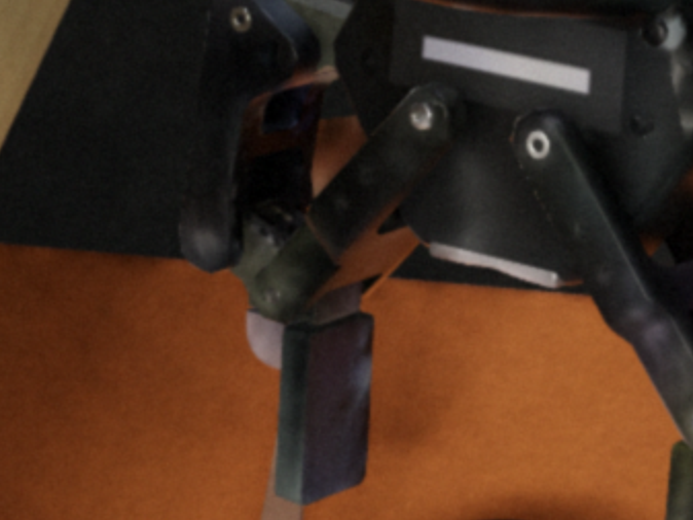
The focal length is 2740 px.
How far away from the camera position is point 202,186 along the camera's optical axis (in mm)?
550

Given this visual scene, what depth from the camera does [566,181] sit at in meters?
0.489

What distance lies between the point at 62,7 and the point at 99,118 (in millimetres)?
982

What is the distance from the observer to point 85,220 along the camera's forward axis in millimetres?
1464

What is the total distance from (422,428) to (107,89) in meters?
0.939

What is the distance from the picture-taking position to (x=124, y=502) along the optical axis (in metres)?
0.615

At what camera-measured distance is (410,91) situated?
515 mm

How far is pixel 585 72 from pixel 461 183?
0.119ft

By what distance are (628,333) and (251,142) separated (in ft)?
0.318

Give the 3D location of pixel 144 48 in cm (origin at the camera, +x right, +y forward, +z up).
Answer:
(-11.3, 153.4, 11.8)

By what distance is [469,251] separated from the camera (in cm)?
51.4

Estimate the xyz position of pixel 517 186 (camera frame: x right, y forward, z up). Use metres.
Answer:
(0.031, 0.503, 0.014)

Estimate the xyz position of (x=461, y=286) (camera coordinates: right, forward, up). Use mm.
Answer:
(26, 627, -6)

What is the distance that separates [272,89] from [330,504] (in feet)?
0.352

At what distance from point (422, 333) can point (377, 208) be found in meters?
0.108

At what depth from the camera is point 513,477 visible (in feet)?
1.934

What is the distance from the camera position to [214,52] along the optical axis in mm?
541

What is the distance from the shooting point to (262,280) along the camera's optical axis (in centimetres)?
54.5
